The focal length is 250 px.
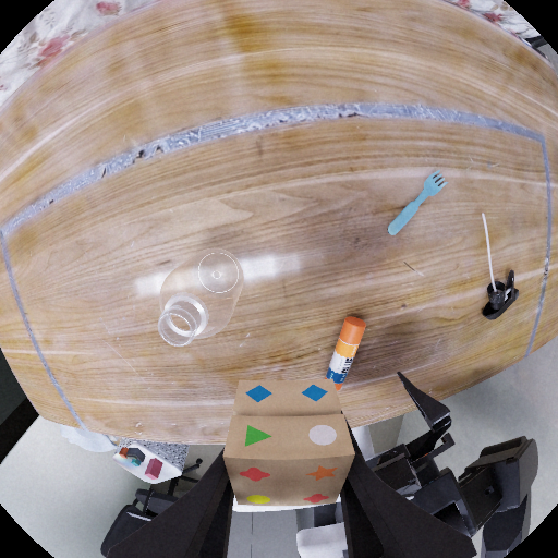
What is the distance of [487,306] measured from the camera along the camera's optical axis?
0.981 ft

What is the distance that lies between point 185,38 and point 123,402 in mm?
560

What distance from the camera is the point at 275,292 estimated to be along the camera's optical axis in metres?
0.28

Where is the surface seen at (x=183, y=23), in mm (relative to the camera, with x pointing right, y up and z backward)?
(-124, 332, -178)

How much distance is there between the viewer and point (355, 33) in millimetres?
191

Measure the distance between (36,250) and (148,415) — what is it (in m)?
0.34

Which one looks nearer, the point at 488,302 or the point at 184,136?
the point at 184,136

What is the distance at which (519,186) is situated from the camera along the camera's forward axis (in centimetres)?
24.7

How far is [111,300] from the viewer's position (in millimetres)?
281

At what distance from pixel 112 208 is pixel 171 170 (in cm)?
9.2

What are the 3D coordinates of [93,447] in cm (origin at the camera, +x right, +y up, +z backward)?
(-100.3, -90.9, -83.9)

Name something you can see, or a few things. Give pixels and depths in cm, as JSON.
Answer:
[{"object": "orange glue stick", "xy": [342, 355], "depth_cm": 28.3}, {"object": "cube", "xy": [286, 449], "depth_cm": 7.4}, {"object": "clear bottle", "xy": [184, 294], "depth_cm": 16.2}, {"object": "blue toy fork", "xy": [403, 217], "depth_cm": 25.9}]

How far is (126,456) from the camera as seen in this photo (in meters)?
0.71

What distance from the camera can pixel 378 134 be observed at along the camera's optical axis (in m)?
0.23

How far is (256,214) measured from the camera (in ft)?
0.85

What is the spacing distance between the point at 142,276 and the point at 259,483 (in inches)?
10.64

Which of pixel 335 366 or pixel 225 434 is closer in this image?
pixel 335 366

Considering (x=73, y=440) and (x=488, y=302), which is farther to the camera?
(x=73, y=440)
